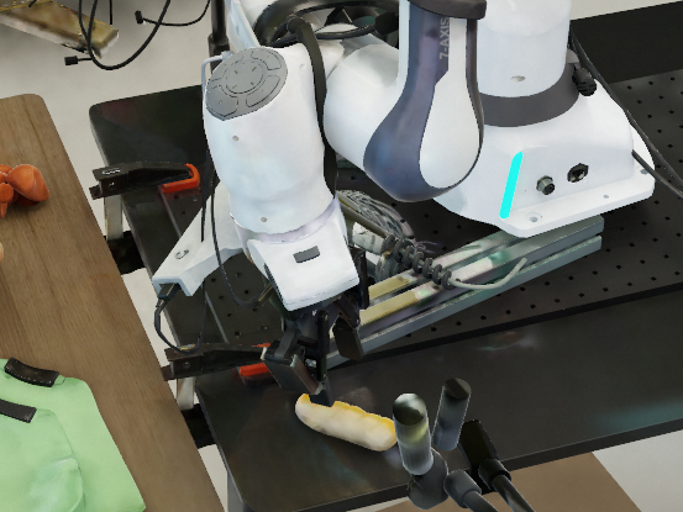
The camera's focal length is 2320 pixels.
Query: In this picture, how far from the camera is the green cloth @ column 1, row 439? Report lengths in feet. Reply in plain English.
Result: The distance between the lens and the green cloth @ column 1, row 439 is 7 feet.
Query: hey which is further back, the spot at column 361, row 38 or the spot at column 8, row 346
Reply in plain English.
Result: As for the spot at column 361, row 38 and the spot at column 8, row 346, the farther away is the spot at column 8, row 346.
Query: Compute the depth of the spot at column 410, row 88 in camera coordinates. Report lengths in feet. Reply in plain English.
Result: Along the camera's viewing axis, the spot at column 410, row 88 is 6 feet out.
Query: Tell me the distance from the viewpoint to the plush toy @ column 27, row 184. Report lengths in feet. Reply in plain English.
Result: Seen from the camera, the plush toy @ column 27, row 184 lies at a depth of 7 feet.
Query: dist the green cloth @ column 1, row 439 to the spot at column 410, row 88? Report lengths in feet. Reply in plain English.
Result: The straight-line distance between the green cloth @ column 1, row 439 and the spot at column 410, row 88 is 2 feet.
Query: How far is the spot at column 656, row 503 from where the picture was taken? Report lengths in feet. Reply in plain English.
Result: From the look of it, the spot at column 656, row 503 is 10 feet from the camera.
Query: please estimate depth for the spot at column 193, row 72
Report lengths in feet. Reply in plain English.
Result: The distance between the lens and the spot at column 193, row 72 is 12 feet.
Query: Is the gap between the camera and the spot at column 435, row 495 smaller than 5 feet? Return a boolean.
Result: False
